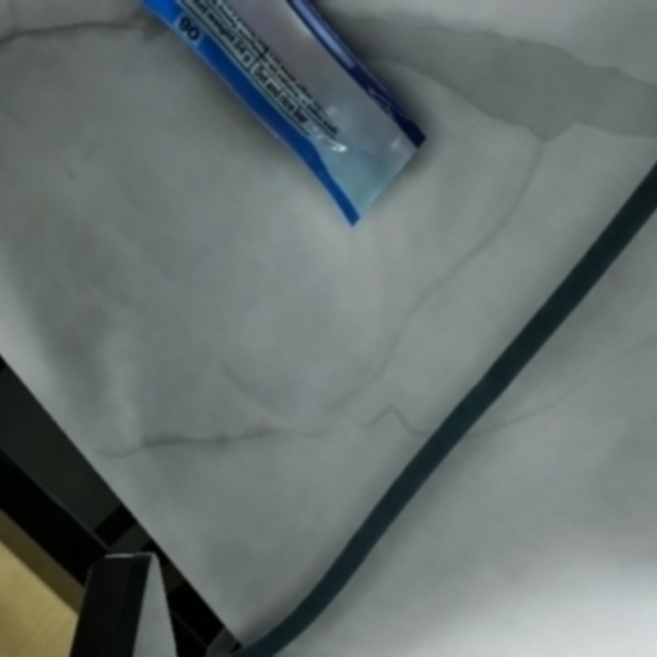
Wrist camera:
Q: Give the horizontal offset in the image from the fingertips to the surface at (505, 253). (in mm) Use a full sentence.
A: The lateral move that lines the hand up with the surface at (505, 253) is 35 millimetres right.
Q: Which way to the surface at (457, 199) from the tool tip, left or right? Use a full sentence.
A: For alignment with the surface at (457, 199), the direction of travel is right.
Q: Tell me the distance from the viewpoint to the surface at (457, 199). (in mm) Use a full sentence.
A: Seen from the camera, the surface at (457, 199) lies at a depth of 389 millimetres.
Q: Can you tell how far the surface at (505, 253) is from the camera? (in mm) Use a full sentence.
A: In this image, the depth of the surface at (505, 253) is roughly 387 millimetres.
